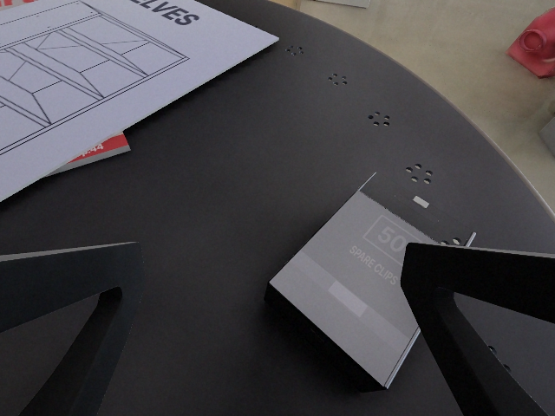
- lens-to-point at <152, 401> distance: 107 mm
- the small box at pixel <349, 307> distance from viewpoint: 114 mm
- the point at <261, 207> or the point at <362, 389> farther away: the point at <261, 207>
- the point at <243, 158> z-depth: 184 mm
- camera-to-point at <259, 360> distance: 120 mm
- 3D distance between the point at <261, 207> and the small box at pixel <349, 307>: 73 mm
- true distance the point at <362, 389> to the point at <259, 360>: 41 mm
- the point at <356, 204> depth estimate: 144 mm
